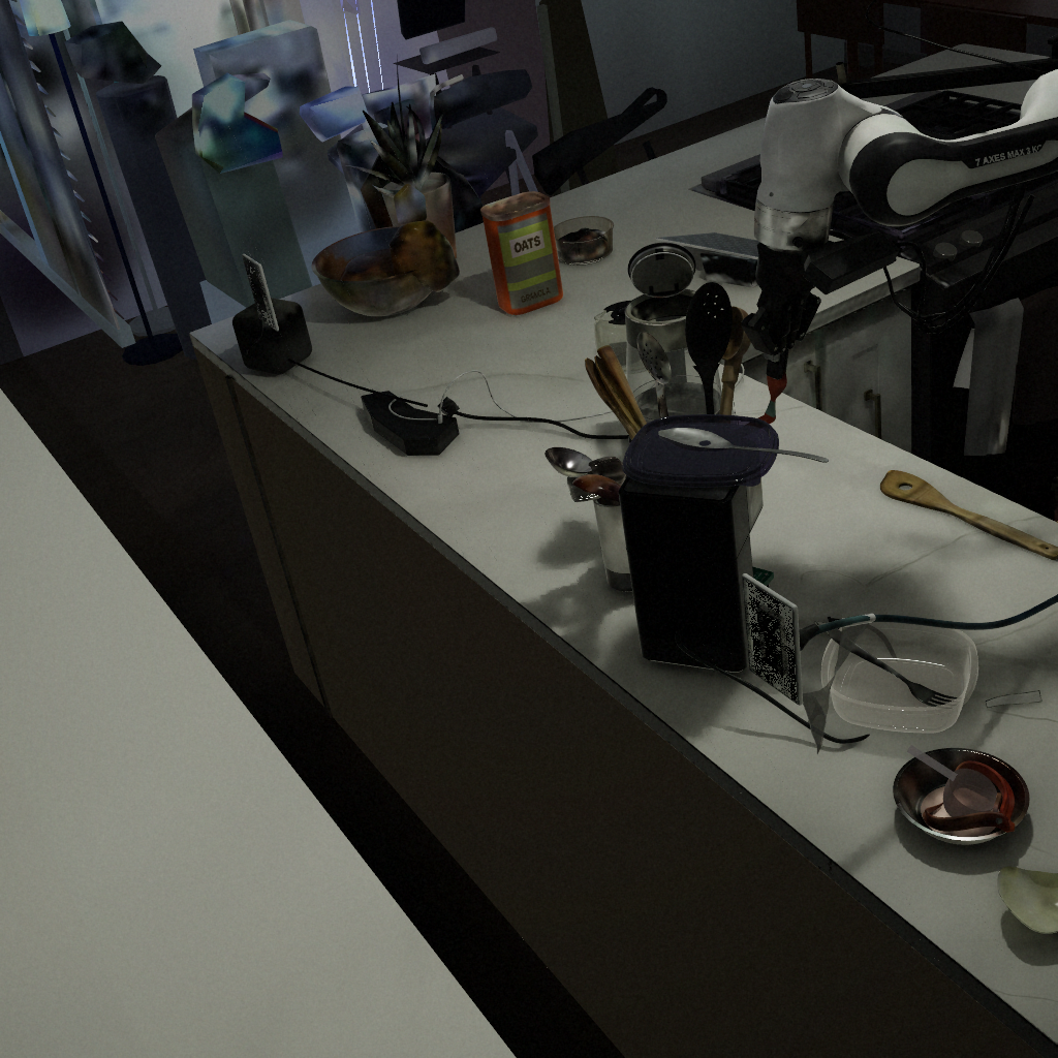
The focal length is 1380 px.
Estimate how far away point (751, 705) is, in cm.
164.3
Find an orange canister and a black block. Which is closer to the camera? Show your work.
Orange canister: at (515, 255), depth: about 262.9 cm
Black block: at (405, 430), depth: about 229.6 cm
Compare the depths: 229.6 < 262.9
Closer: black block
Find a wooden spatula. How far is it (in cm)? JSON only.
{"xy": [923, 494], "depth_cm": 195.0}
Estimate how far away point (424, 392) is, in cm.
247.9
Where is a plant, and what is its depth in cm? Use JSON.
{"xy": [398, 149], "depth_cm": 285.9}
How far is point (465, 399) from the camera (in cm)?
243.0
